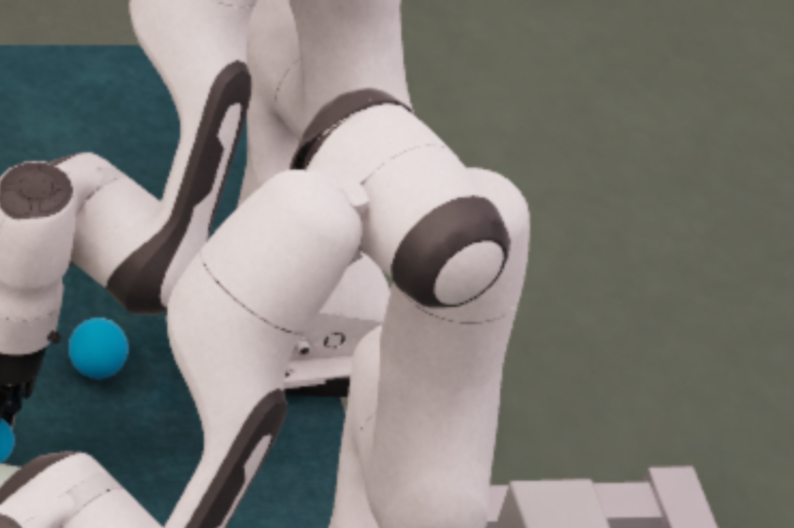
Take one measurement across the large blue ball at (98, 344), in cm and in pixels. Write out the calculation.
True span ~ 6.4 cm
Endpoints: (98, 317), (98, 379)
Apparent span = 379 - 317 = 62 px
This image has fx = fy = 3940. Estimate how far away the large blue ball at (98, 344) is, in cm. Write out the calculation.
Depth = focal length * true span / apparent span = 3940 * 6.4 / 62 = 406.7 cm
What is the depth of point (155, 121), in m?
4.382
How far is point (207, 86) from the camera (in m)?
3.602
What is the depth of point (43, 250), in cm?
363.9
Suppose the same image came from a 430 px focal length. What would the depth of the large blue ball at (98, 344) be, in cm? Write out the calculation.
Depth = focal length * true span / apparent span = 430 * 6.4 / 62 = 44.4 cm
